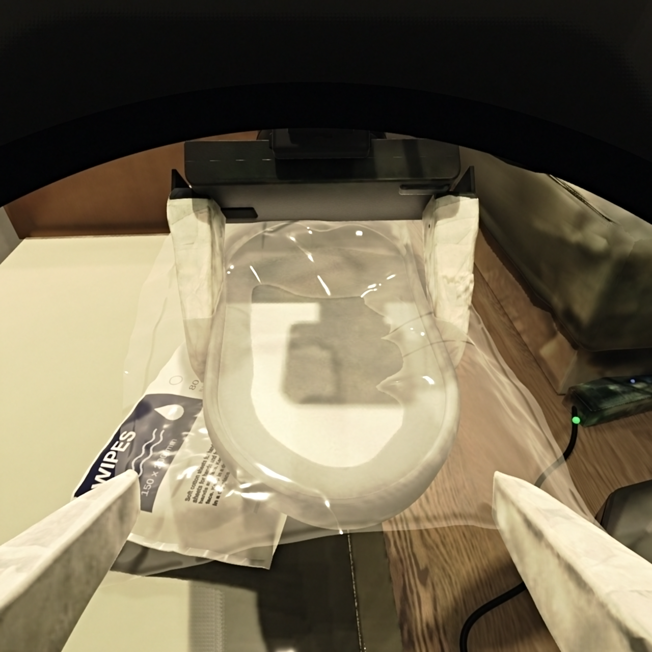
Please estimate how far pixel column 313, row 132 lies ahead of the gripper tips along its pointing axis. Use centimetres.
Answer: 5.8 centimetres
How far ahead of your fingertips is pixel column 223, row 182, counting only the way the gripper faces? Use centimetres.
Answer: 6.2 centimetres
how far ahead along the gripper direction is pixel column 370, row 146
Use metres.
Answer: 0.065 metres
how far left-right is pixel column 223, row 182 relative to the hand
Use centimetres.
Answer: 3.7 centimetres left
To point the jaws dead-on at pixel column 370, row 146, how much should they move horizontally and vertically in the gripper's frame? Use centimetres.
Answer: 2.0 centimetres right, then 10.8 centimetres up
